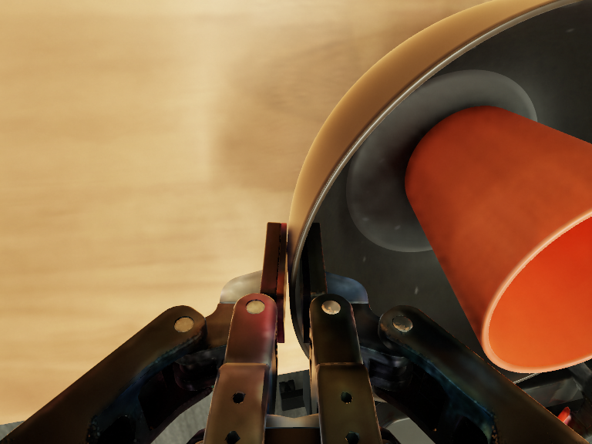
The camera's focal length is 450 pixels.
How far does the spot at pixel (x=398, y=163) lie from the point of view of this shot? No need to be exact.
approximately 20 centimetres

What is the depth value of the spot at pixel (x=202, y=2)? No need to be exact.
approximately 16 centimetres

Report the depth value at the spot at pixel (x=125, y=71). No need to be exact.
approximately 17 centimetres

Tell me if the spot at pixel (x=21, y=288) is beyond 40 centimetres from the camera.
no

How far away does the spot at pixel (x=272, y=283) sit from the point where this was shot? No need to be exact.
approximately 13 centimetres

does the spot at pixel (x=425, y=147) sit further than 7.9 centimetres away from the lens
yes

